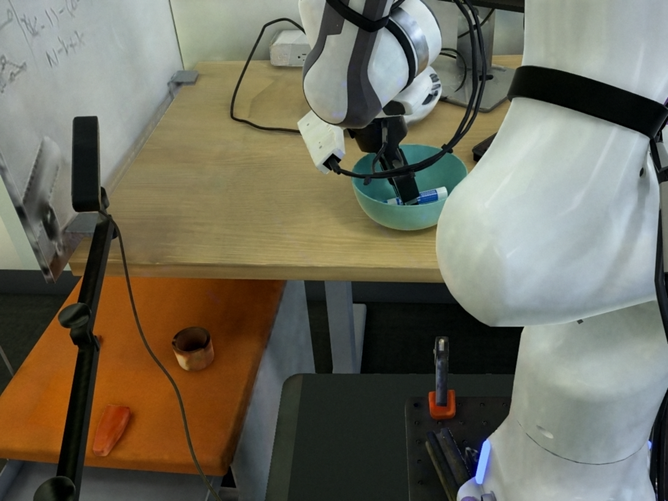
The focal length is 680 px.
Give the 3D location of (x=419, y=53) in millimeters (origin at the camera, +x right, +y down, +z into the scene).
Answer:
(97, -222, 760)

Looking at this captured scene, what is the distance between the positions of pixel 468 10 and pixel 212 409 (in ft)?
2.953

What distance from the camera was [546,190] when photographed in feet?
1.249

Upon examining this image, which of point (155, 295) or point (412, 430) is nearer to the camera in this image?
point (412, 430)

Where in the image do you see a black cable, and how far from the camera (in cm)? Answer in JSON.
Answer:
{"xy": [231, 110], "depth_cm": 132.4}

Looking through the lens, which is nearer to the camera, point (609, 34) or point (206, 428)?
point (609, 34)

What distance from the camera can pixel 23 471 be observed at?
107.9 cm

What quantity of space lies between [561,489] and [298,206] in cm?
63.4

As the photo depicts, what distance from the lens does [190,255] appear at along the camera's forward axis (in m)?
0.984

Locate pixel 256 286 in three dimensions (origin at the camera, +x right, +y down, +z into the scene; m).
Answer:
(-0.144, 0.067, 1.261)

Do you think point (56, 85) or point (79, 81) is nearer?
point (56, 85)

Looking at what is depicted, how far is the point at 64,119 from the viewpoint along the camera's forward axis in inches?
41.25

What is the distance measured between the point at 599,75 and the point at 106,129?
99.2 centimetres

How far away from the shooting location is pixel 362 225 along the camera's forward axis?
1.014m

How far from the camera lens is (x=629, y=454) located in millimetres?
524

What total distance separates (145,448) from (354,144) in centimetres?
61.1

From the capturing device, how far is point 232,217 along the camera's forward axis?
3.456 feet

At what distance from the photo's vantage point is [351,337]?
161.7cm
